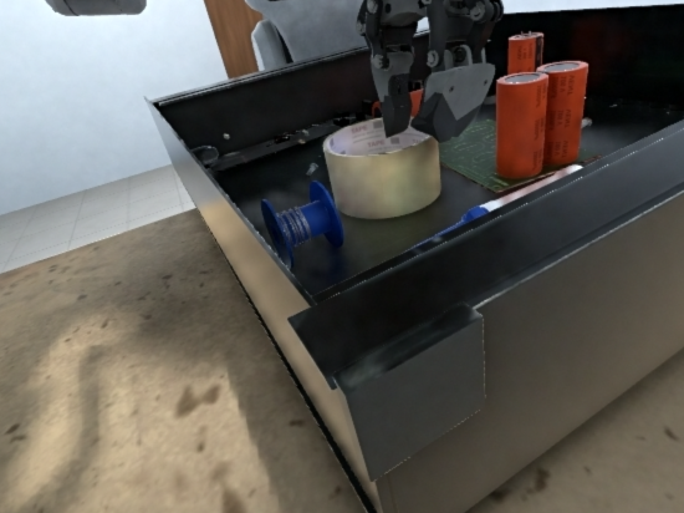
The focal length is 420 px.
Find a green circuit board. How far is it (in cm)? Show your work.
Pixel: (524, 112)
Edge pixels: (501, 77), (535, 179)
Size in pixels = sqrt((535 - 501)^2 + (179 - 77)^2) = 108 px
True size: about 8.1 cm
Distance = focal length * true size / size in pixels = 420 * 8.1 / 108 = 31.5 cm
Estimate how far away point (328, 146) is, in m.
0.341
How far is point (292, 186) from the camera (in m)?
0.406
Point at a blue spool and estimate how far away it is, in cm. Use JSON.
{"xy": [284, 235], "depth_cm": 25.5}
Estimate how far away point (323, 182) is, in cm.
40.0
